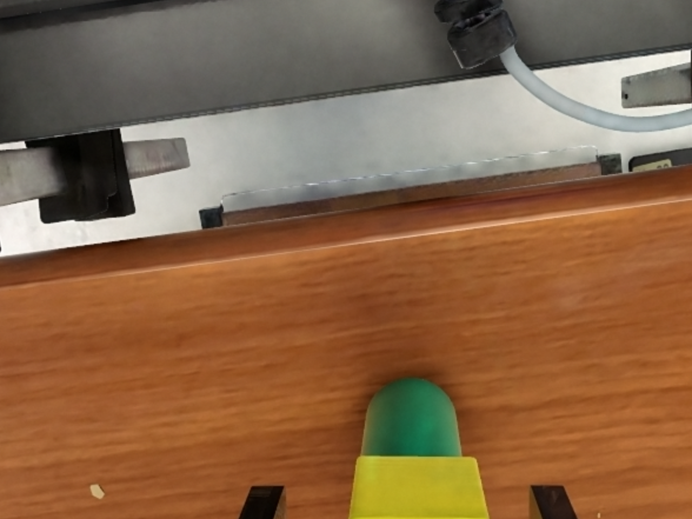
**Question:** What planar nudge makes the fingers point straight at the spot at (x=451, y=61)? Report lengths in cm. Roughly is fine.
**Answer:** Right 1 cm; up 11 cm

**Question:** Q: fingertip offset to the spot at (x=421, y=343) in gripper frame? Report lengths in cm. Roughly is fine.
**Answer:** Right 1 cm; up 2 cm; forward 8 cm

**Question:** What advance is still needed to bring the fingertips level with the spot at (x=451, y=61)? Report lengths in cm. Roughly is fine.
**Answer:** 9 cm

